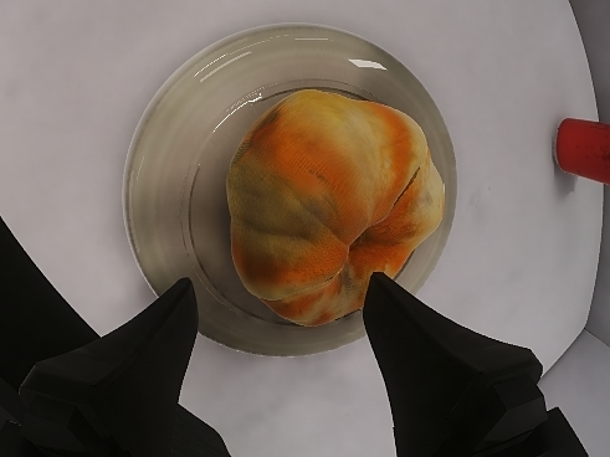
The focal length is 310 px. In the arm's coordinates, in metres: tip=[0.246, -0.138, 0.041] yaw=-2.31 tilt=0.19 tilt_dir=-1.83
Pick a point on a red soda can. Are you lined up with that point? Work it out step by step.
Red soda can: pixel (590, 144)
Spot straight below the gripper: (267, 258)
Gap right in the picture ≈ 0.283 m
Gap up in the picture ≈ 0.082 m
Picture right, in the arm's axes = (cos(yaw), sin(yaw)) = (cos(-2.31), sin(-2.31)) = (-0.674, -0.739)
Picture up, in the arm's axes = (-sin(yaw), cos(yaw)) = (0.739, -0.674)
Move = gap right * picture right + gap up * picture up = 0.283 * (-0.674, -0.739) + 0.082 * (0.739, -0.674) = (-0.130, -0.264) m
New position = tip + move = (0.246, -0.138) + (-0.130, -0.264) = (0.116, -0.402) m
Distance to move = sqrt((-0.130)^2 + (-0.264)^2) = 0.294 m
Lined up (within 0.02 m)? 0.294 >= 0.02, so no
